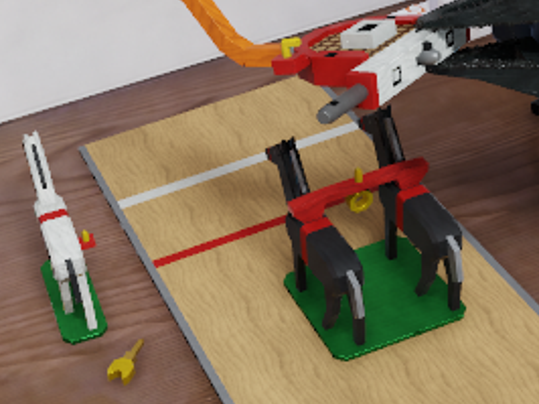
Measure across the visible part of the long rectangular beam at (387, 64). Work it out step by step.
Physical size: about 2.5 cm
Opposite edges: (378, 52), (403, 88)
Size in the image = sqrt((403 - 378)^2 + (88 - 52)^2) = 44 px
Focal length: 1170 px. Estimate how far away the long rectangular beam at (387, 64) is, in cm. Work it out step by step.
Distance from the camera = focal length * physical size / size in the image = 1170 * 2.5 / 44 = 66.5 cm
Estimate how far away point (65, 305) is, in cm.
94.0
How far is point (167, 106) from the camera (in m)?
1.180
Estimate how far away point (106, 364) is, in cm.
91.3
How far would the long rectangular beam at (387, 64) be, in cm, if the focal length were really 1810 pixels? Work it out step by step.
Distance from the camera = focal length * physical size / size in the image = 1810 * 2.5 / 44 = 102.8 cm
